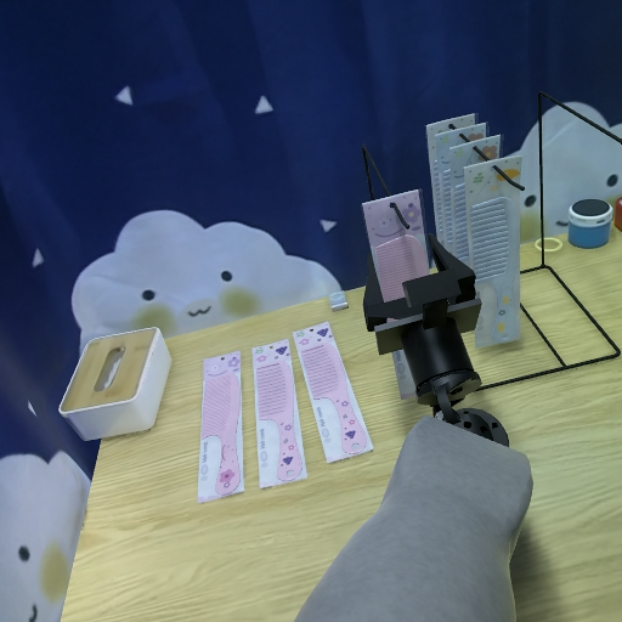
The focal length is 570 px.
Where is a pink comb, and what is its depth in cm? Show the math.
Position in the image: (326, 365)
Opposite edges: (308, 398), (352, 384)
Apparent span = √((352 − 308)² + (398 − 384)²) = 46 px
True span ≈ 6.2 cm
Depth = focal length × true span ÷ apparent span = 570 × 6.2 ÷ 46 = 76.8 cm
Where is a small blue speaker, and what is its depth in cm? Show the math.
Position in the image: (582, 230)
Opposite edges: (588, 248), (591, 199)
Apparent span = √((591 − 588)² + (248 − 199)²) = 49 px
True span ≈ 7.7 cm
Depth = focal length × true span ÷ apparent span = 570 × 7.7 ÷ 49 = 89.6 cm
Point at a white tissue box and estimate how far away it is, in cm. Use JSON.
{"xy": [125, 420], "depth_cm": 78.7}
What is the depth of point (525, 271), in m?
0.876
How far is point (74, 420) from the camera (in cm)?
78.3
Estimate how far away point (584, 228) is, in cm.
87.1
